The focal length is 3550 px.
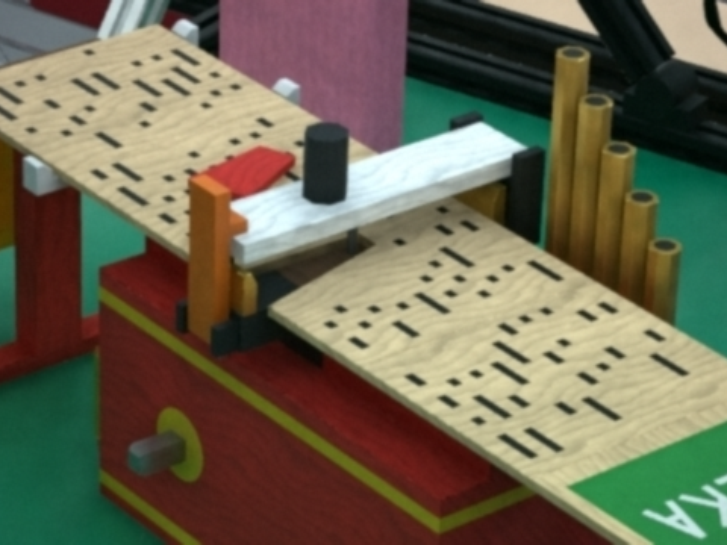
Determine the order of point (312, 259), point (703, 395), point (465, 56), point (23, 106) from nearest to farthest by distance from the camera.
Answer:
point (703, 395) → point (312, 259) → point (23, 106) → point (465, 56)

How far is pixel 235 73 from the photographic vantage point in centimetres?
145.2

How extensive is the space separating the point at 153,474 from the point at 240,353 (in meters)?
0.125

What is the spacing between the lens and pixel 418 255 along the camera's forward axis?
1.318m

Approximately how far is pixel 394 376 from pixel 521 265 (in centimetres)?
9.7

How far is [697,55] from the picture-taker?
6.041 feet

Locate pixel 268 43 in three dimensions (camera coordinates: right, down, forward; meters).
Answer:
(-0.044, -0.107, 1.655)

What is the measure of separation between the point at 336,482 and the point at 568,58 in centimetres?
17.8

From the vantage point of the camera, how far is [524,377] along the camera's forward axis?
124.0 cm

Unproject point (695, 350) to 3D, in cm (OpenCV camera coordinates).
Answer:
(11.8, 2.8, 126.1)

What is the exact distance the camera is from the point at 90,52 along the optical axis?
1.465 m

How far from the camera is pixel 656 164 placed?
1715 mm

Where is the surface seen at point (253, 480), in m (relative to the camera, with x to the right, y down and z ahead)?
(-0.041, 0.079, 1.338)

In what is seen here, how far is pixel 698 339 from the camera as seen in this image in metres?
1.564

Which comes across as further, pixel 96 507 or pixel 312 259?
pixel 96 507

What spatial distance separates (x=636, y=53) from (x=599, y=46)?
3.78 inches

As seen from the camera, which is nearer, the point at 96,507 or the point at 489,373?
the point at 489,373

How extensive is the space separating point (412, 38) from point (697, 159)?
0.172 meters

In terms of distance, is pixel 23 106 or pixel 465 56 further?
pixel 465 56

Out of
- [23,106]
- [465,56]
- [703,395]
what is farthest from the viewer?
[465,56]

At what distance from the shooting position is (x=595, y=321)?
1.278 meters

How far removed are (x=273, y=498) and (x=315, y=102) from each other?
35.7 centimetres

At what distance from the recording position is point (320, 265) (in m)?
1.317
